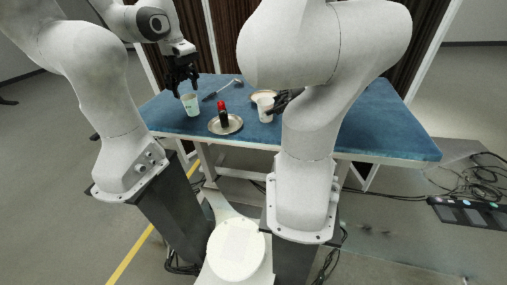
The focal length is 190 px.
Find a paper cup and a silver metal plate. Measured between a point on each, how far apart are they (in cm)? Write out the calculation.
Paper cup: pixel (188, 102), depth ≈ 77.7 cm
Silver metal plate: pixel (216, 129), depth ≈ 73.5 cm
Offset across the image ≈ 16.7 cm
Depth offset = 77.7 - 73.5 = 4.2 cm
Distance = sqrt(offset across the image^2 + depth offset^2) = sqrt(16.7^2 + 4.2^2) = 17.2 cm
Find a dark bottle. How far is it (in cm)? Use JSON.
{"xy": [224, 121], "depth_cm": 70.8}
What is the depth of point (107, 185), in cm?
49.2
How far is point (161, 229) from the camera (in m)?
0.795
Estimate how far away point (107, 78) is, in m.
0.377
